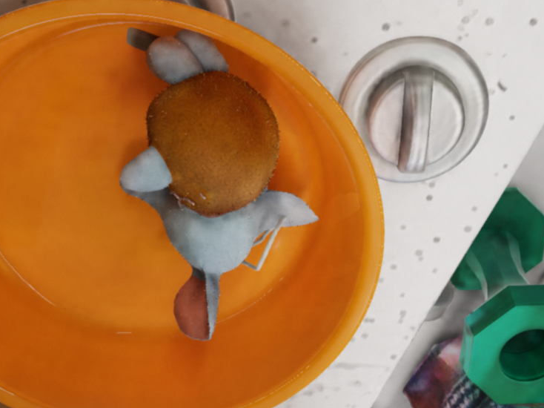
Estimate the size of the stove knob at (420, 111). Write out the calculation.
Real size ≈ 3.4 cm
Edge pixels: (378, 154), (452, 81)
Size in pixels = sqrt((452 - 378)^2 + (154 - 81)^2) = 104 px
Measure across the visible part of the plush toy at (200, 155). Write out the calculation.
Real size ≈ 7.6 cm
Edge pixels: (152, 40), (246, 265)
Size in pixels = sqrt((246 - 152)^2 + (265 - 40)^2) = 244 px
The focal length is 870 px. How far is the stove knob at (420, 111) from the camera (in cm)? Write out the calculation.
Distance = focal length * real size / size in pixels = 870 * 3.4 / 104 = 28.4 cm
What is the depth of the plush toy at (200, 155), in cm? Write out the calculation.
Distance = focal length * real size / size in pixels = 870 * 7.6 / 244 = 27.1 cm
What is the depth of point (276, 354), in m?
0.32
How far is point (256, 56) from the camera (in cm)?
23.9
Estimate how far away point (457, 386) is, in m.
1.01
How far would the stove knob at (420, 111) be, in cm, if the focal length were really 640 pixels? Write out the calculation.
Distance = focal length * real size / size in pixels = 640 * 3.4 / 104 = 20.9 cm
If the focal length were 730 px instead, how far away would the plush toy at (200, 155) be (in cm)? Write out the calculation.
Distance = focal length * real size / size in pixels = 730 * 7.6 / 244 = 22.7 cm
